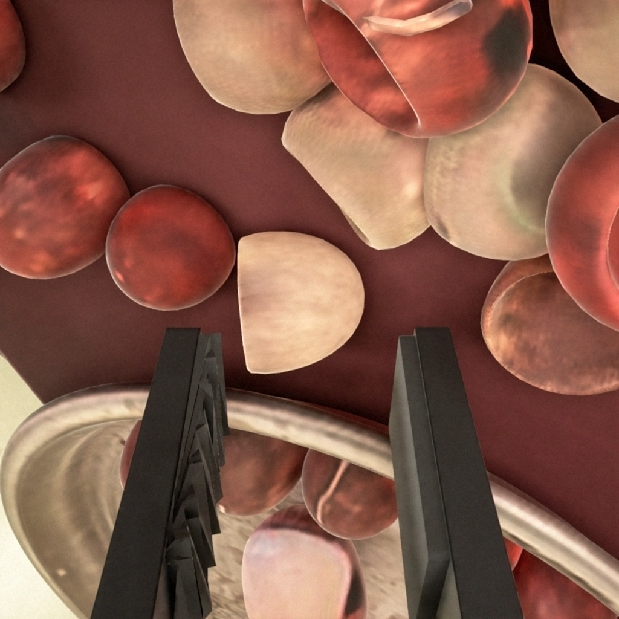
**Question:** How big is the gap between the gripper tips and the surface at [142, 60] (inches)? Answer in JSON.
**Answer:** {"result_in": 3.0}

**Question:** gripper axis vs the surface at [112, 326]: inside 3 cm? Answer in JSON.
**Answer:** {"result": false}

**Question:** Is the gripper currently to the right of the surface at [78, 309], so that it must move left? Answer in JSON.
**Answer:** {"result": true}

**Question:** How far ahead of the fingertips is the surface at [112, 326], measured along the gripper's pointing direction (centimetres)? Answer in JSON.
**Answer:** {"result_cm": 6.1}

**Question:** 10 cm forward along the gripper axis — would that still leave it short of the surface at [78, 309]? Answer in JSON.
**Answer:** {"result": false}

